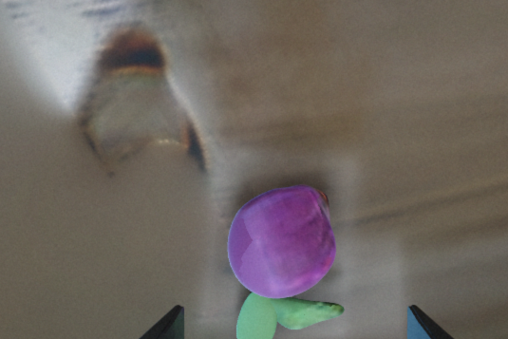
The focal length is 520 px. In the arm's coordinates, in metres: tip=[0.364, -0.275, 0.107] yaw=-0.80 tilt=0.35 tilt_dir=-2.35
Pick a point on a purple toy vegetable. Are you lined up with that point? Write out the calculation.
Purple toy vegetable: pixel (291, 244)
Spot straight below the gripper: (294, 245)
Error right in the image ≈ -0.001 m
Error up in the image ≈ 0.001 m
Image right, in the arm's axes = (cos(yaw), sin(yaw)) = (cos(-0.80), sin(-0.80)) = (0.697, -0.717)
Image up, in the arm's axes = (-sin(yaw), cos(yaw)) = (0.717, 0.697)
Move = error right * image right + error up * image up = -0.001 * (0.697, -0.717) + 0.001 * (0.717, 0.697) = (0.000, 0.001) m
New position = tip + move = (0.364, -0.275) + (0.000, 0.001) = (0.364, -0.274) m
Distance to move = sqrt(0.000^2 + 0.001^2) = 0.001 m
Lined up (within 0.02 m)? 0.001 < 0.02, so yes
